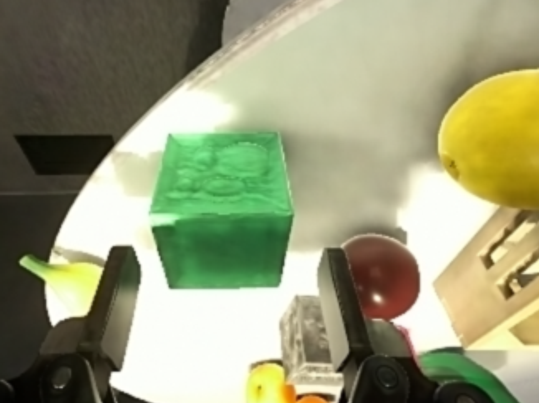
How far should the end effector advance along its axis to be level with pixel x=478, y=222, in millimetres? 54 mm
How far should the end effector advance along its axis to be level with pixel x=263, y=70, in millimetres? 53 mm
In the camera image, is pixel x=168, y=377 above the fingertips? no
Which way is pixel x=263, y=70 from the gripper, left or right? right
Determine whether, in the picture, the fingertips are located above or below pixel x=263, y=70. below
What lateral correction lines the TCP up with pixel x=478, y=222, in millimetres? right 159 mm
